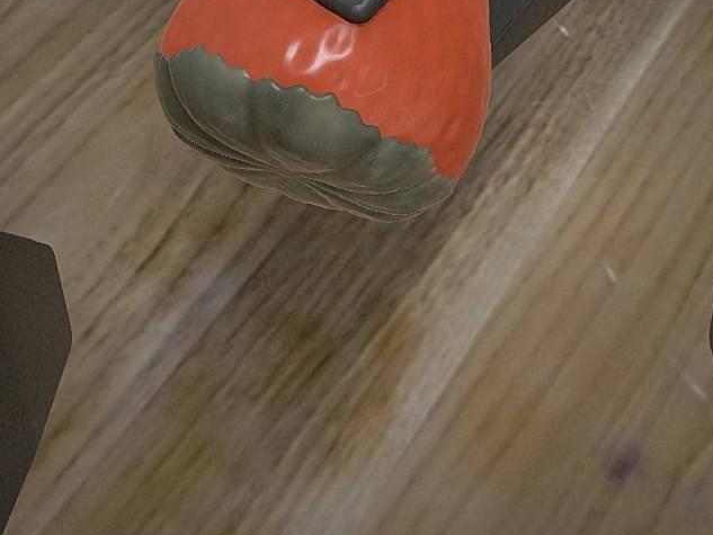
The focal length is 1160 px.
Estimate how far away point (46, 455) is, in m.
0.253
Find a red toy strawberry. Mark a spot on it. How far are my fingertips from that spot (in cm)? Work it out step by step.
Where the fingertips would meet: at (390, 287), depth ≈ 10.6 cm
Red toy strawberry: at (345, 88), depth ≈ 13.1 cm
Ahead = object depth - fingertip depth = 13.1 - 10.6 = 2.5 cm
Right of the fingertips ≈ -0.5 cm
Down from the fingertips ≈ -2.1 cm
Straight-line distance = sqrt(ahead^2 + right^2 + down^2) = sqrt(2.5^2 + (-0.5)^2 + (-2.1)^2) = 3.3 cm
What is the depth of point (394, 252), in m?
0.298
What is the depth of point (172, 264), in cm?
28.6
